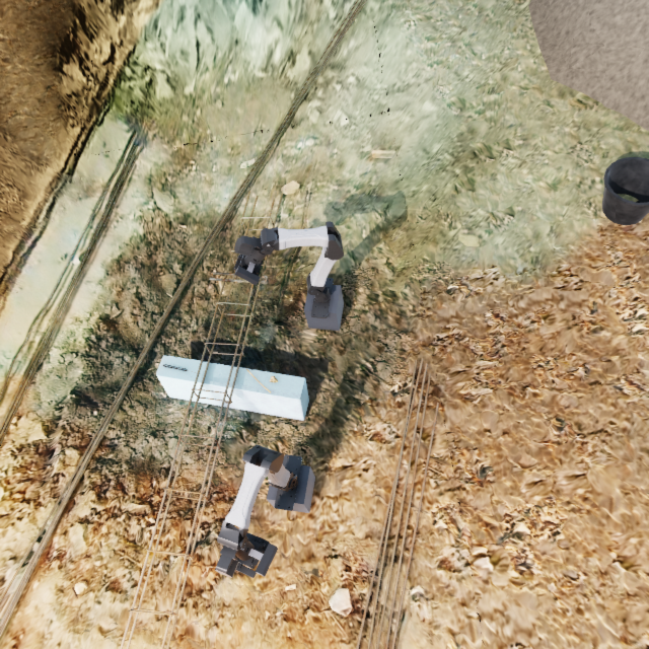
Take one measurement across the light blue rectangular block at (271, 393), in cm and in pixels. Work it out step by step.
Physical size ≈ 31.7 cm
Edges: (234, 387), (309, 400)
Size in pixels = sqrt((309 - 234)^2 + (400 - 387)^2) = 76 px
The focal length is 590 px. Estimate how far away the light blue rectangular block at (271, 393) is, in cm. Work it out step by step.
Depth = focal length * physical size / size in pixels = 590 * 31.7 / 76 = 246.1 cm
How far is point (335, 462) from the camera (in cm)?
235.3
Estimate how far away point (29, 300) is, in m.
2.948
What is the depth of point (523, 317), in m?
2.580
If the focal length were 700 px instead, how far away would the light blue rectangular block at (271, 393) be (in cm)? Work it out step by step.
Depth = focal length * physical size / size in pixels = 700 * 31.7 / 76 = 292.0 cm
